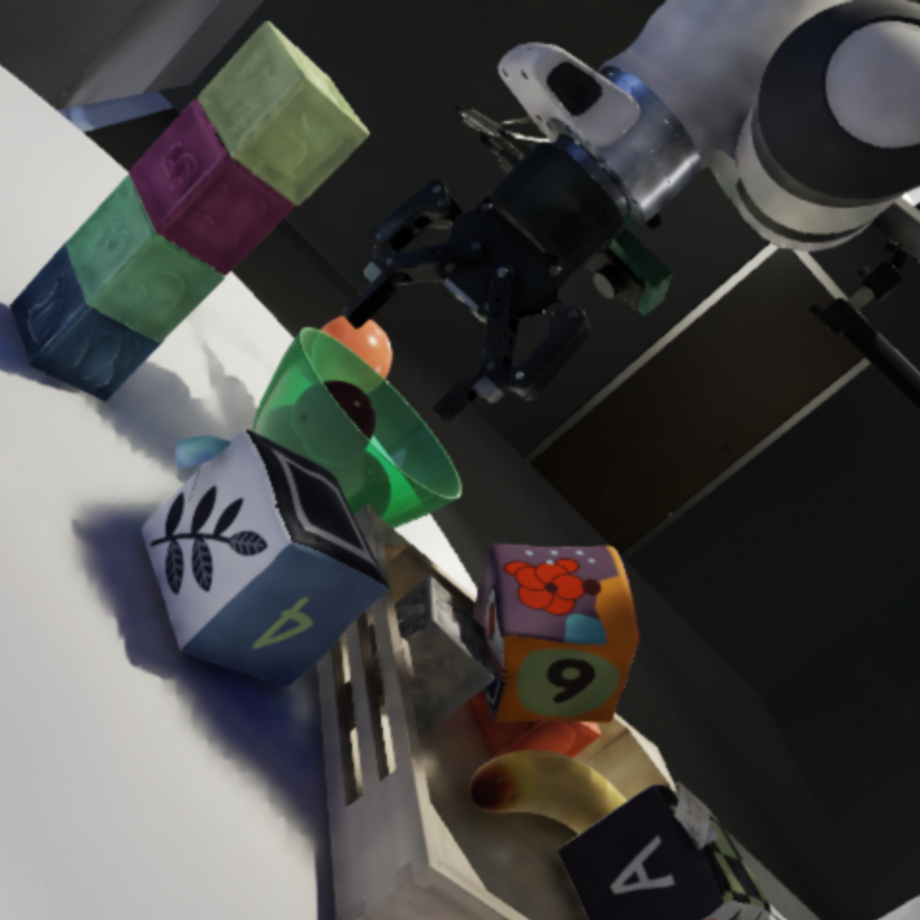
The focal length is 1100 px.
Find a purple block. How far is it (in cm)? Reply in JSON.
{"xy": [201, 166], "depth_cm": 55.3}
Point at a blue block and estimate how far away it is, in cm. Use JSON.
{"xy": [106, 360], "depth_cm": 60.8}
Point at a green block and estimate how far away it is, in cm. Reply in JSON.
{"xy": [153, 306], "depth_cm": 59.5}
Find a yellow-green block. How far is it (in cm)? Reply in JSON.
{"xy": [266, 102], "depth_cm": 54.0}
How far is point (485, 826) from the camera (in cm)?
61.3
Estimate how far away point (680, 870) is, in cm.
59.4
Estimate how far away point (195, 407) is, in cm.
72.8
